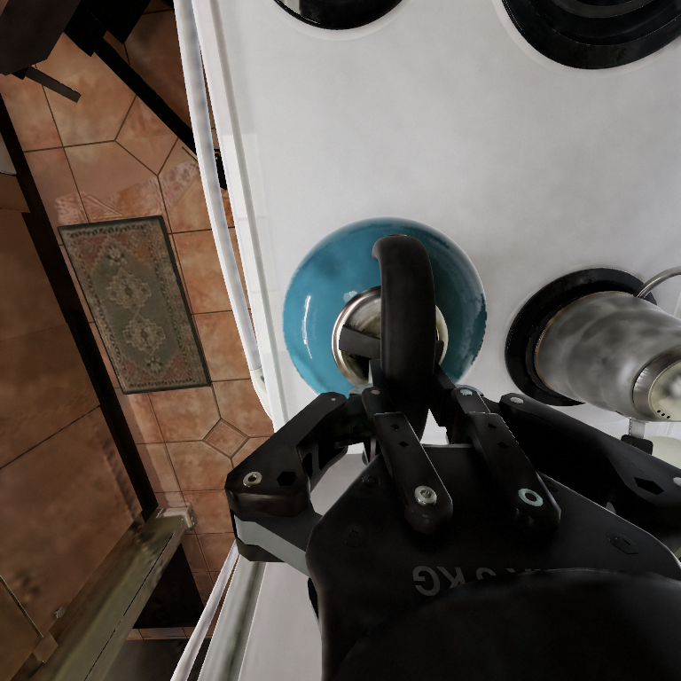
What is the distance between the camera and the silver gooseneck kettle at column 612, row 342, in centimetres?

27.5

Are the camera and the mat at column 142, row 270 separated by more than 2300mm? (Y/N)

N

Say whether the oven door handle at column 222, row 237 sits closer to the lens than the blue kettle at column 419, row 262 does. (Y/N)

N

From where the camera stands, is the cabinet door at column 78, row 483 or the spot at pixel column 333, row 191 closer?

spot at pixel column 333, row 191

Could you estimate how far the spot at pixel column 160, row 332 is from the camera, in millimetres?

1293

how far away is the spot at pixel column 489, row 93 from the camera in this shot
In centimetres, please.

28.0

